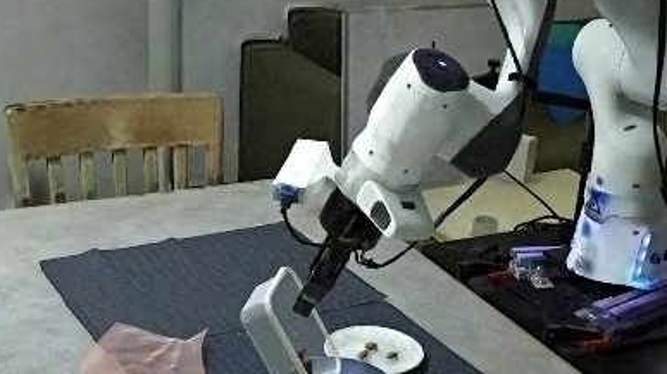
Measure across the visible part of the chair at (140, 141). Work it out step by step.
True size ≈ 42.0 cm
Edge pixels: (8, 156), (223, 132)
Size in the image = √((223 - 8)² + (156 - 132)²) = 216 px
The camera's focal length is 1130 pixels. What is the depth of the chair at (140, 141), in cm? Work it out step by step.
Distance = focal length · true size / size in the image = 1130 · 42.0 / 216 = 219.7 cm
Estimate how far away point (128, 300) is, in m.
1.687
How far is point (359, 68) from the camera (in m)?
3.138
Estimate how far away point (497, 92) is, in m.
1.311
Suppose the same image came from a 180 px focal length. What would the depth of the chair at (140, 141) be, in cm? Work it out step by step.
Distance = focal length · true size / size in the image = 180 · 42.0 / 216 = 35.0 cm
